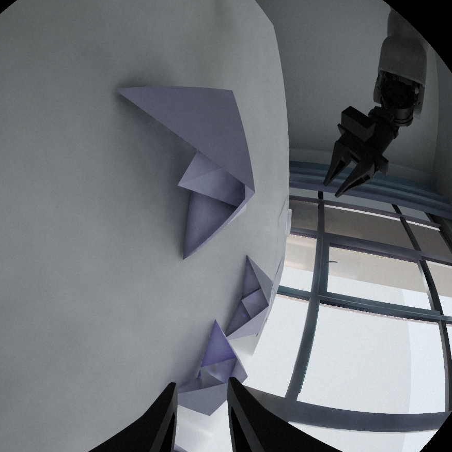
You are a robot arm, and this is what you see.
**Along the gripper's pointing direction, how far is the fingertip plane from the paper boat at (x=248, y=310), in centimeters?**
~26.9 cm

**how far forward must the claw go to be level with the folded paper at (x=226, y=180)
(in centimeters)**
~8.3 cm

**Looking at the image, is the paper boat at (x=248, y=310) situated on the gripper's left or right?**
Right

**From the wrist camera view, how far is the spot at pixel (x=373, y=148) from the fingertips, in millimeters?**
~353 mm

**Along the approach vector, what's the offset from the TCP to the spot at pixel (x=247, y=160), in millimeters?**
~40 mm

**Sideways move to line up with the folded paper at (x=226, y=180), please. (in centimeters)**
Right 1.9 cm

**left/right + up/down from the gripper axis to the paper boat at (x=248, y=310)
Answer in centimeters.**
Right 8.9 cm and down 9.0 cm

